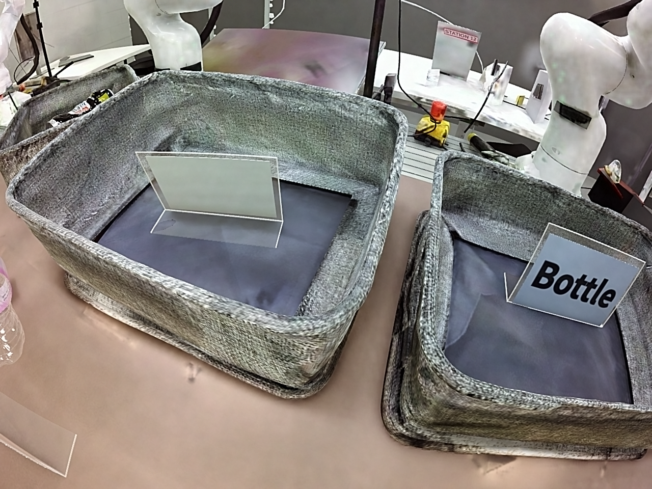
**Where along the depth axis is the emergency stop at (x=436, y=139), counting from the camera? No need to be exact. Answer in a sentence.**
Seen from the camera, the emergency stop at (x=436, y=139) lies at a depth of 72 cm.

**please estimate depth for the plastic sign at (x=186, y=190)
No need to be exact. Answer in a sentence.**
Measured from the camera, the plastic sign at (x=186, y=190) is 26 cm away.

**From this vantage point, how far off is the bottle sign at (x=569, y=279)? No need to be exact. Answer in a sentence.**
The distance between the lens and the bottle sign at (x=569, y=279) is 21 cm.

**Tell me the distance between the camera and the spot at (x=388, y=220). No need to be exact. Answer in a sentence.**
In camera coordinates, the spot at (x=388, y=220) has a depth of 16 cm.

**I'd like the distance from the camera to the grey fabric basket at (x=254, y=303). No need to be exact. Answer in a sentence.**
From the lens, the grey fabric basket at (x=254, y=303) is about 23 cm away.

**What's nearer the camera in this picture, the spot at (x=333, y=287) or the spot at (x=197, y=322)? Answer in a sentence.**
Weighing the spot at (x=333, y=287) against the spot at (x=197, y=322) for camera distance, the nearer is the spot at (x=197, y=322).

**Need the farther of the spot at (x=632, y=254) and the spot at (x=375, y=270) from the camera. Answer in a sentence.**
When the spot at (x=632, y=254) and the spot at (x=375, y=270) are compared by camera distance, the farther is the spot at (x=632, y=254).

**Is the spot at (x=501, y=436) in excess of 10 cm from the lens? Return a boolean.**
True

